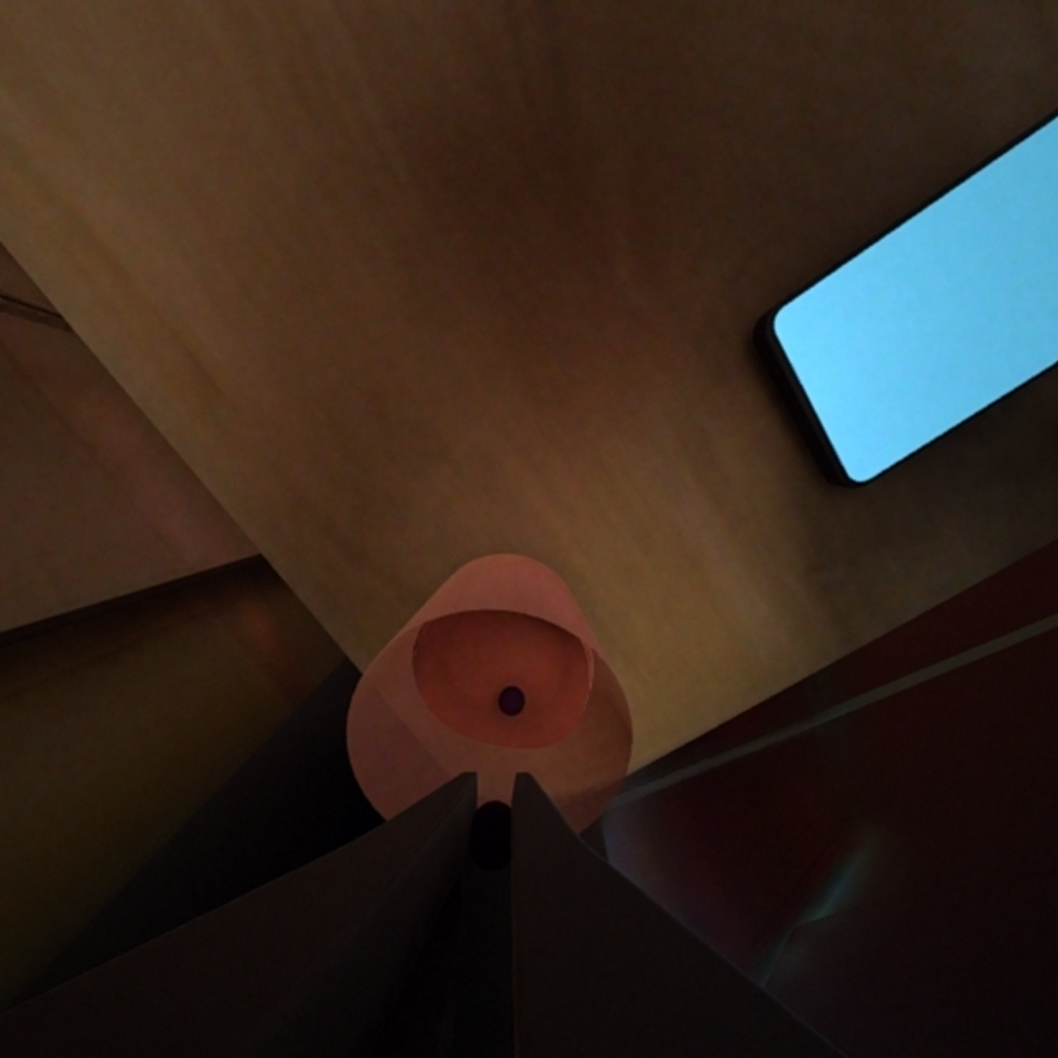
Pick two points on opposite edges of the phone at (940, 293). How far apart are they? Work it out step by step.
Physical size ≈ 7.4 cm
Endpoints: (891, 223), (1011, 395)
Size in pixels = sqrt((1011 - 891)^2 + (395 - 223)^2) = 210 px
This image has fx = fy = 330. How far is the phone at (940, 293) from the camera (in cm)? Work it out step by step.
Depth = focal length * physical size / size in pixels = 330 * 7.4 / 210 = 11.6 cm
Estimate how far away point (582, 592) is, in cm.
13.8
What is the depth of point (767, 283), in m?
0.119
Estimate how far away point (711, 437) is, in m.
0.128
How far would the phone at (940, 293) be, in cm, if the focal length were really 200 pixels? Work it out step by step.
Depth = focal length * physical size / size in pixels = 200 * 7.4 / 210 = 7.0 cm
